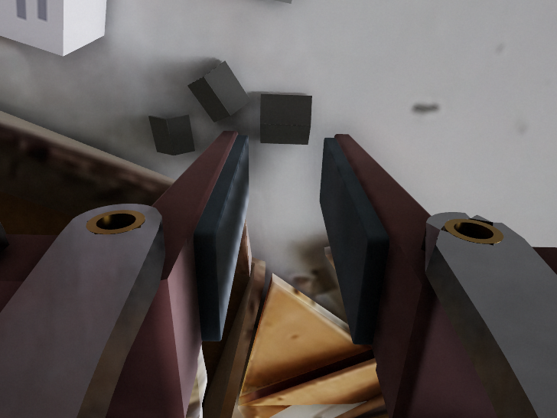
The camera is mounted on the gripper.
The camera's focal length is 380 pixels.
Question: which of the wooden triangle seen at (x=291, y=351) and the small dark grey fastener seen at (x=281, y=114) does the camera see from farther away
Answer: The wooden triangle is further.

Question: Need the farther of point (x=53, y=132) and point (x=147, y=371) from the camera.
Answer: Point (x=53, y=132) is farther.

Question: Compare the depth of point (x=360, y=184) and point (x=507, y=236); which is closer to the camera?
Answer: The nearer one is point (x=507, y=236).

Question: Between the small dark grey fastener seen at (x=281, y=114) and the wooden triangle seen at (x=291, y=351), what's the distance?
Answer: Somewhere around 99 mm.

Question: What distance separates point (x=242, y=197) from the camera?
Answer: That's 92 mm.

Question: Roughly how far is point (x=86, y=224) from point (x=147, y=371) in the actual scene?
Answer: Somewhere around 18 mm.

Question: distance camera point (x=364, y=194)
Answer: The depth is 67 mm.

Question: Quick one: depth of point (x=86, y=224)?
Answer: 41 mm.

